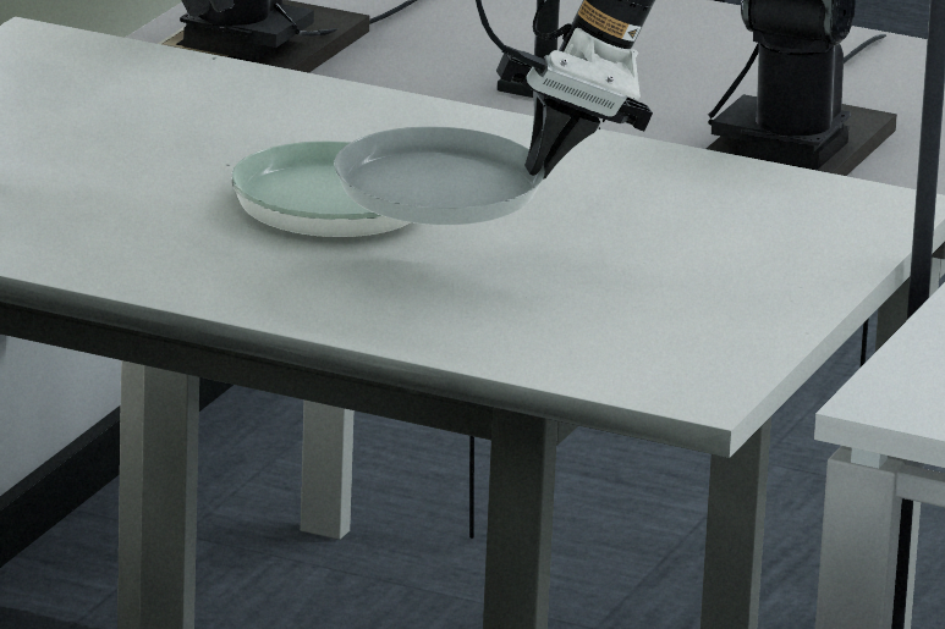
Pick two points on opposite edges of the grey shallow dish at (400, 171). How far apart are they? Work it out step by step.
Physical size: about 18.1 cm
Edge pixels: (337, 175), (544, 175)
Size in pixels = 544 - 337 = 207 px
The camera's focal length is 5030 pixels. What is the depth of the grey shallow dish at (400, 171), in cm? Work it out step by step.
Distance = focal length * physical size / size in pixels = 5030 * 18.1 / 207 = 439.8 cm
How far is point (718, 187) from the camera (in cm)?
466.3
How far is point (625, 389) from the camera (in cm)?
421.7
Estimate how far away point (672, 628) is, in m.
5.466
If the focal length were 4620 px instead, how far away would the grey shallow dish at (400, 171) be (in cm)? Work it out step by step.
Distance = focal length * physical size / size in pixels = 4620 * 18.1 / 207 = 404.0 cm
